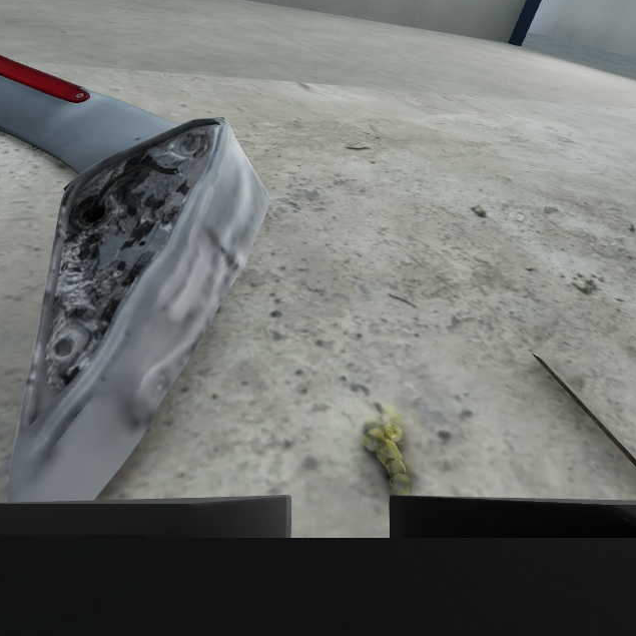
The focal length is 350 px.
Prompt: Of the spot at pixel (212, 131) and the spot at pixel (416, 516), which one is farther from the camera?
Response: The spot at pixel (212, 131).

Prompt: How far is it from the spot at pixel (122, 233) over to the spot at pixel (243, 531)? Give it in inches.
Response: About 8.9 inches.

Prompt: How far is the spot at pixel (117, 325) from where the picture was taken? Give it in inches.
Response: About 7.6 inches.

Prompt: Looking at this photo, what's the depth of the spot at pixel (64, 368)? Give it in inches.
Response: About 7.4 inches.

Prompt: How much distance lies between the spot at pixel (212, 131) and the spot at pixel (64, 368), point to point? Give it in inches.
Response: About 6.9 inches.

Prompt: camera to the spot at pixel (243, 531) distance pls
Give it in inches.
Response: About 1.7 inches.

